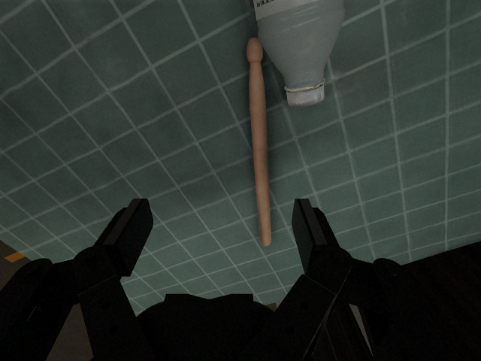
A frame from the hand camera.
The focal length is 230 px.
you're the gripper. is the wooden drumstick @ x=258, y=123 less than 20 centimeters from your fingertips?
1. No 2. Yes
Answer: 2
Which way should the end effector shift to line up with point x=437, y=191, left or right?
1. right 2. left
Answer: 1
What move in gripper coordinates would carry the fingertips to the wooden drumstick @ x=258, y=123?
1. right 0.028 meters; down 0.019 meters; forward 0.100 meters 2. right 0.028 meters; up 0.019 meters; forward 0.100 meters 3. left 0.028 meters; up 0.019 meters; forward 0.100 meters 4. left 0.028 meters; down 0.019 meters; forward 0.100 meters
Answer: 2
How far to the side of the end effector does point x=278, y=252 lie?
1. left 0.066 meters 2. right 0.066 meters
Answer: 2
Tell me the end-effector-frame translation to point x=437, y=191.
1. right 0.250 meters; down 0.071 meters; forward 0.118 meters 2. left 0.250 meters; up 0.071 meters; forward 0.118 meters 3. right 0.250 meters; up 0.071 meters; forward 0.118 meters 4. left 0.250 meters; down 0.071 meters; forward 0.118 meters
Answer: 1
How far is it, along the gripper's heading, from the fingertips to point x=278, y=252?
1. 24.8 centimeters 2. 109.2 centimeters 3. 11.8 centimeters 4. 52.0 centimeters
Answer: 3
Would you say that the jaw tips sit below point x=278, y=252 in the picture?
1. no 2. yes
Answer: 1
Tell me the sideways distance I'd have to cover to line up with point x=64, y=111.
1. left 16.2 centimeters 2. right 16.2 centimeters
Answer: 1
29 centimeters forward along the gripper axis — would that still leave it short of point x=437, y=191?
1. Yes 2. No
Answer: 2
